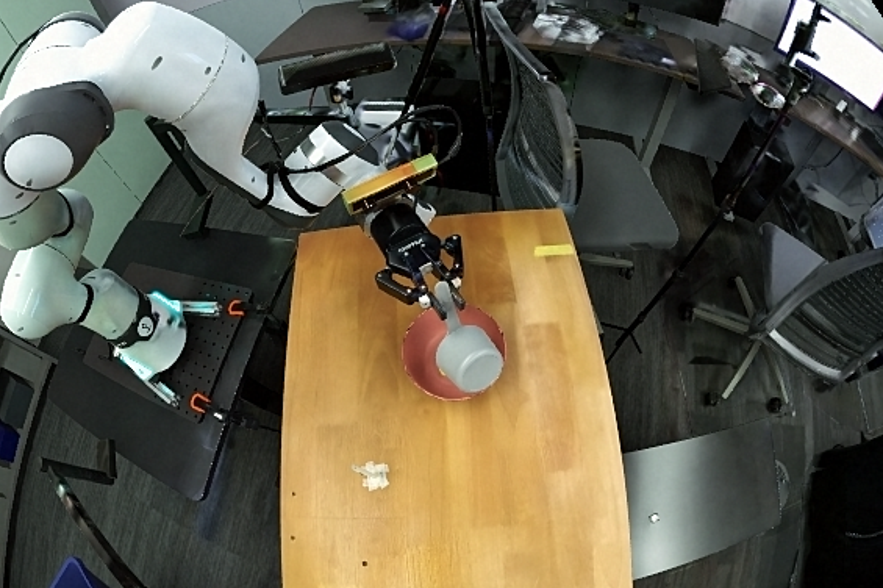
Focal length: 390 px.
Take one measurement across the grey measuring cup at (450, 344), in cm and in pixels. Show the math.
Real span ≈ 7.0 cm
Edges: (436, 355), (475, 325)
Span in pixels = √((475 − 436)² + (355 − 325)²) = 49 px
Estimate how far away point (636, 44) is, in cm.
115.9
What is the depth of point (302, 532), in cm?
58.2
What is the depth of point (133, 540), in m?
1.261
